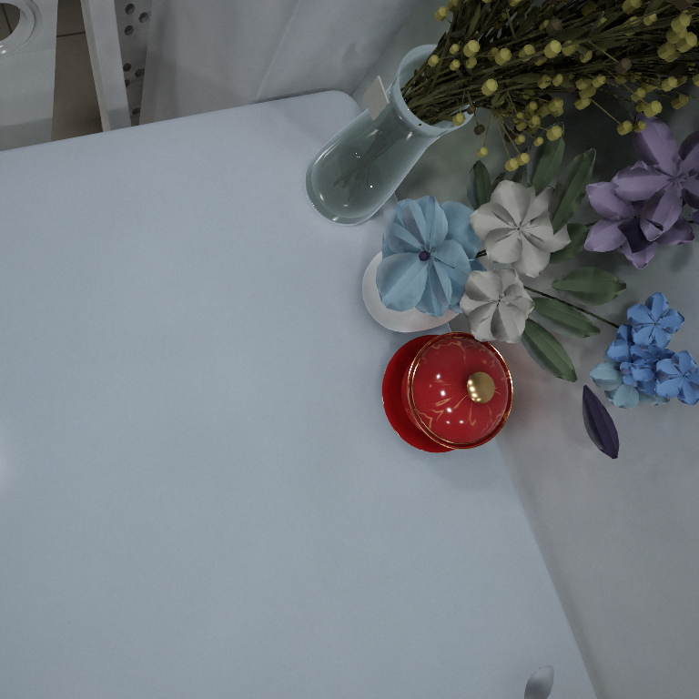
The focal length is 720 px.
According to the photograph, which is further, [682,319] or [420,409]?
[420,409]

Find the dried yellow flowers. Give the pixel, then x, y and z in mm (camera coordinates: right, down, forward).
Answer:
[447, 86], at (66, -177, 485)

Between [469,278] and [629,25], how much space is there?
0.201 metres

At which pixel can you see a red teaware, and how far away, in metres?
(469, 387), 0.634 metres

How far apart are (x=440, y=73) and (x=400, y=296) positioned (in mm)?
166

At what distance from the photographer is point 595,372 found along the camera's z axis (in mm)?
516

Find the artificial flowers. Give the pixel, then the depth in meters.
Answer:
(491,301), 0.508 meters

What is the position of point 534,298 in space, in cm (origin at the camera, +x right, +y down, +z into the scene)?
(13.4, -3.7, 52.3)

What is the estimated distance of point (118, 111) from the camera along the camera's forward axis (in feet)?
2.496

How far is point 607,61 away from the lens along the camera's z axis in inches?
15.17

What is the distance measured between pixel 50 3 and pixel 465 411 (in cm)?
51.4

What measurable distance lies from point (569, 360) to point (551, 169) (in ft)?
0.461

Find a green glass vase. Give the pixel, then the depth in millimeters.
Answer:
(342,180), 650 millimeters

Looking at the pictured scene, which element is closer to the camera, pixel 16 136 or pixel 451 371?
pixel 451 371

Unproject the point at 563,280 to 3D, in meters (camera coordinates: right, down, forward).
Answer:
(0.145, -0.046, 0.488)

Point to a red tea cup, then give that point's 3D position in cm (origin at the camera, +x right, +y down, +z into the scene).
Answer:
(408, 373), at (5.6, 2.3, 68.6)

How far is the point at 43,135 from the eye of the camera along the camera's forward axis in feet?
2.489

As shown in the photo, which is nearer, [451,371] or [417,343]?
[451,371]

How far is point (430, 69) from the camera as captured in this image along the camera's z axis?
19.40 inches

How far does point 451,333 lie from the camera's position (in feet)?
2.223

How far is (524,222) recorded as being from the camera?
485 millimetres

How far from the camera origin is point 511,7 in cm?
42.9
